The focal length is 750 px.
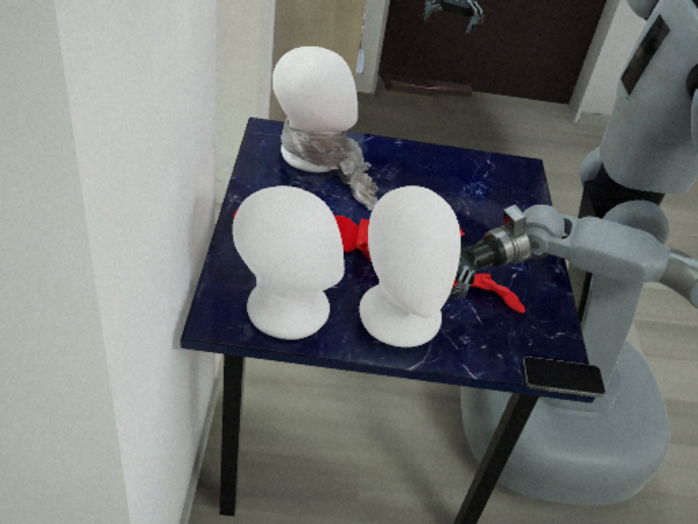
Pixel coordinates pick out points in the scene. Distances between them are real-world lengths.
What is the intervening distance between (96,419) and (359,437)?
1.231 meters

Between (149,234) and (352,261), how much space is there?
589 millimetres

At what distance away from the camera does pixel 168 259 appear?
4.291 ft

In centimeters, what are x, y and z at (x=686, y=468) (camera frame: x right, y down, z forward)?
(102.9, 63.0, 227.4)

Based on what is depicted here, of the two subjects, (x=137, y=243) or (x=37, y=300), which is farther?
(x=137, y=243)

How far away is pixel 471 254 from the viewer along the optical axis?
1.471 m

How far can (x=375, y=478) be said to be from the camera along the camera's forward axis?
2117 millimetres

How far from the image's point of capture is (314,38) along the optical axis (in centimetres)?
258.2

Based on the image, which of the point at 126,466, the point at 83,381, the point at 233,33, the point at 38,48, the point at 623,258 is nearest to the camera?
the point at 38,48

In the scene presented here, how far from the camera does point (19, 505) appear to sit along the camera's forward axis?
1.264 metres

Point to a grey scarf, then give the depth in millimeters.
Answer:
(330,150), 1817 millimeters

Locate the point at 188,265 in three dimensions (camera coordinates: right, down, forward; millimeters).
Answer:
(-327, 7, 1521)

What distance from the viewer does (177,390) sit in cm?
159.0

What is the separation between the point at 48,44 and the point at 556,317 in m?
1.198

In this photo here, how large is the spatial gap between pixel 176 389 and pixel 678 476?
156.2cm

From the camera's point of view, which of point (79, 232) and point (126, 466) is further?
point (126, 466)

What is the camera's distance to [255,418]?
7.268 feet

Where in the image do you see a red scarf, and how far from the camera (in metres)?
(486,281), 1.591 metres

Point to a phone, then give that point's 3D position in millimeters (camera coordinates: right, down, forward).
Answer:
(577, 378), at (446, 228, 1458)

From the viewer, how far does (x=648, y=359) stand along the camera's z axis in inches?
102.11
